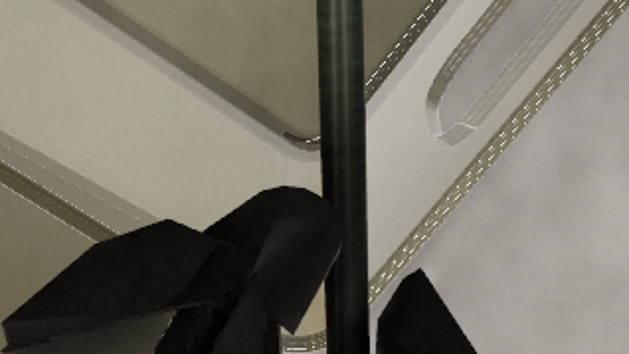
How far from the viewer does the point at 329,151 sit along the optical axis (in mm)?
115

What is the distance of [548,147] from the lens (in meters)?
0.242

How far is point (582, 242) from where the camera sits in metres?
0.250

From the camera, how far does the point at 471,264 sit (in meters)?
0.253

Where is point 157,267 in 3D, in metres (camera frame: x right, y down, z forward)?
(-0.013, 0.007, 0.091)

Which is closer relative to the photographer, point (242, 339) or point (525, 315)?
point (242, 339)

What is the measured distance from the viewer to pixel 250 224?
3.80 inches

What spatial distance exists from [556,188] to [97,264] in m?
0.171

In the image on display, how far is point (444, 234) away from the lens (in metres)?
0.250

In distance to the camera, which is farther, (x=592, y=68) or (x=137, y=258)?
(x=592, y=68)

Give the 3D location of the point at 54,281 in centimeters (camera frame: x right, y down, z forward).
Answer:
(-2.0, 0.8, 8.7)

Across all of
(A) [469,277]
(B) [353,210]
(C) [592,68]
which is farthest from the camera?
(A) [469,277]

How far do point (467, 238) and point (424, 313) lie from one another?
13.4 centimetres

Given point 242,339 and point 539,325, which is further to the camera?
point 539,325

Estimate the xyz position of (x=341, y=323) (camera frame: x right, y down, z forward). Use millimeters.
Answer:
(3, 16, 123)

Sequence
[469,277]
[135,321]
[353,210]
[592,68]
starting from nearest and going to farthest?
[135,321] < [353,210] < [592,68] < [469,277]

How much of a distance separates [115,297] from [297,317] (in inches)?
0.75

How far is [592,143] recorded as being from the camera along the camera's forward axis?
0.241 meters

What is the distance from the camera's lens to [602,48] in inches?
9.15

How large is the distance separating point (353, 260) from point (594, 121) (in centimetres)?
13.3

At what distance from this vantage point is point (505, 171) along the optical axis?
9.60 inches
